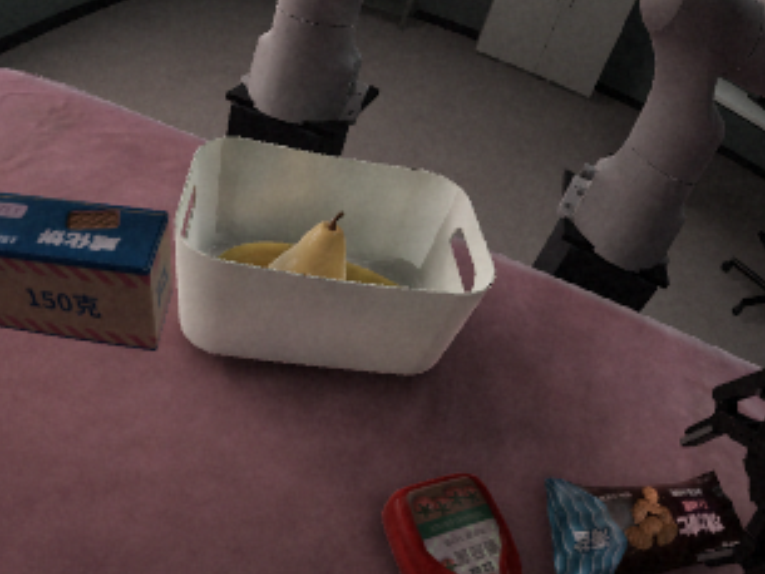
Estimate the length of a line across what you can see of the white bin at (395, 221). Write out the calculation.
True size ≈ 25.1 cm
Edges: (176, 239), (493, 279)
Size in the image = sqrt((493 - 176)^2 + (279 - 239)^2) = 320 px
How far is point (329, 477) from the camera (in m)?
0.370
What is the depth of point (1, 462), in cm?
30.0
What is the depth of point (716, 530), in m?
0.373
